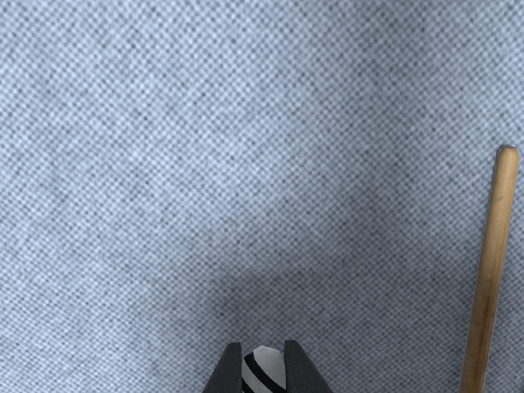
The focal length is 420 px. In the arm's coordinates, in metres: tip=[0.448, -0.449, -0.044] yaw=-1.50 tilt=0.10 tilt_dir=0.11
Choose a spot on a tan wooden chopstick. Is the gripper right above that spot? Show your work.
Tan wooden chopstick: pixel (501, 185)
Where the gripper would land: (261, 325)
Error right in the picture: about 0.060 m
Error up in the picture: about 0.042 m
Picture right, in the arm's axes = (cos(yaw), sin(yaw)) = (cos(-1.50), sin(-1.50)) = (0.071, -0.997)
Picture up, in the arm's axes = (-sin(yaw), cos(yaw)) = (0.997, 0.071)
Move = error right * picture right + error up * picture up = 0.060 * (0.071, -0.997) + 0.042 * (0.997, 0.071) = (0.046, -0.057) m
New position = tip + move = (0.448, -0.449) + (0.046, -0.057) = (0.494, -0.506) m
Distance to move = sqrt(0.046^2 + (-0.057)^2) = 0.073 m
Lined up (within 0.02 m)? 0.073 >= 0.02, so no
